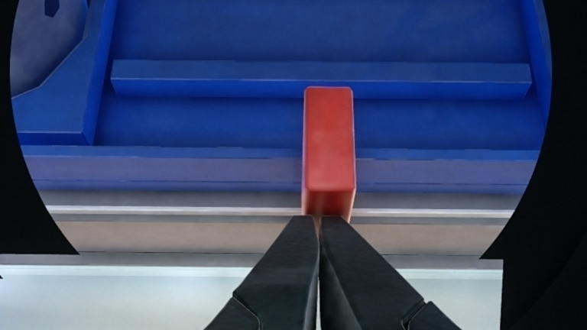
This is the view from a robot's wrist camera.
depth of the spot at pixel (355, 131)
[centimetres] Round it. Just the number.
16
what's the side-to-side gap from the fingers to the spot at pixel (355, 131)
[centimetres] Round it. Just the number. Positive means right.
1
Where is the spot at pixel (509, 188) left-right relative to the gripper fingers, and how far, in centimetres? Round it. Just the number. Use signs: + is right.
5
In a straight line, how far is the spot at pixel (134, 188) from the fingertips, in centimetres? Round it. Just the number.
6
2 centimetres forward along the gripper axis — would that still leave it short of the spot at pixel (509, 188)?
Yes.
